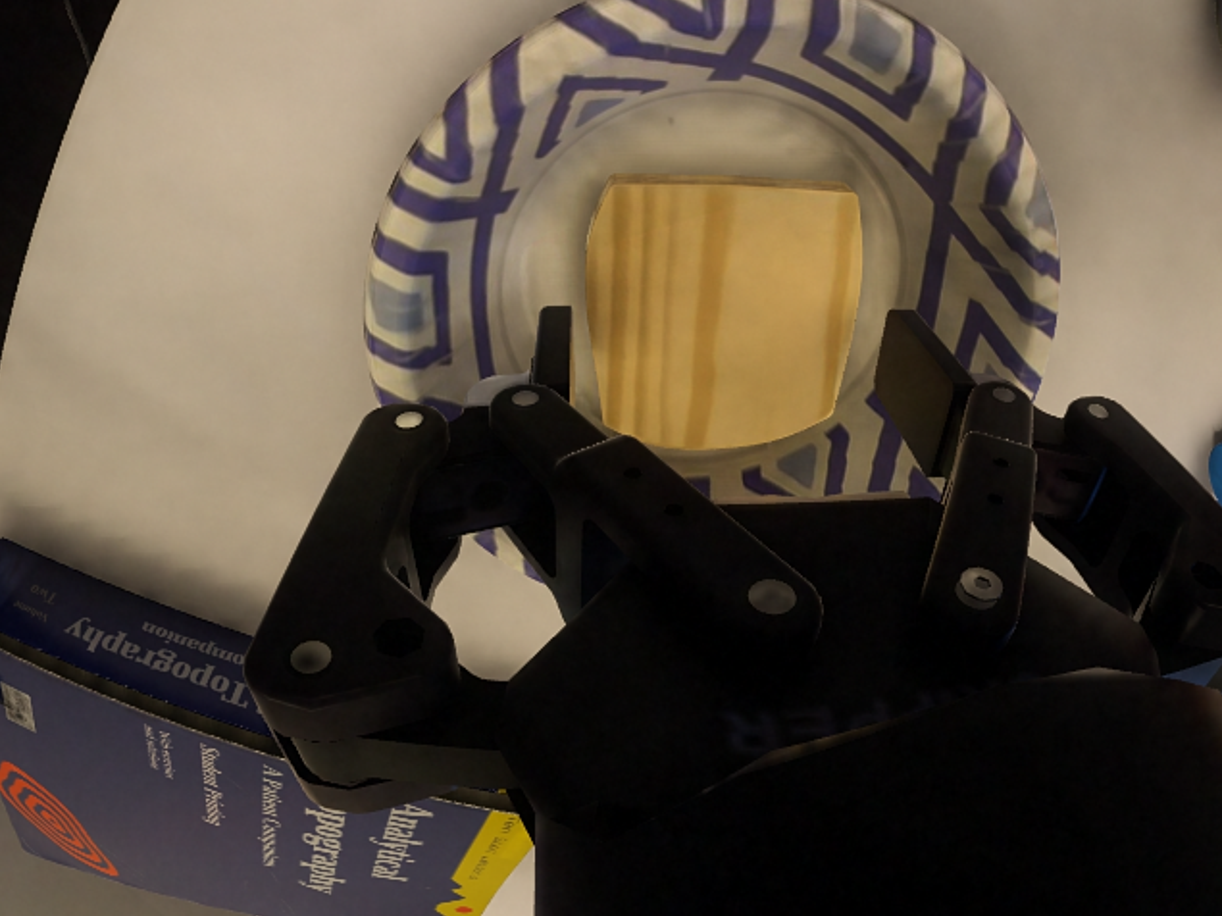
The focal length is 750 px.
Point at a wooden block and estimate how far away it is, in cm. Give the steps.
Pixel: (686, 330)
Endpoints: (586, 311), (855, 311)
Size in the image = 855 - 586 = 269 px
Physical size ≈ 6.4 cm
Distance from the camera = focal length · physical size / size in the image = 750 · 6.4 / 269 = 17.8 cm
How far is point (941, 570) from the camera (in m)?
0.08
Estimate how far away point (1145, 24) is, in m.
0.14
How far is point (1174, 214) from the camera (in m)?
0.17
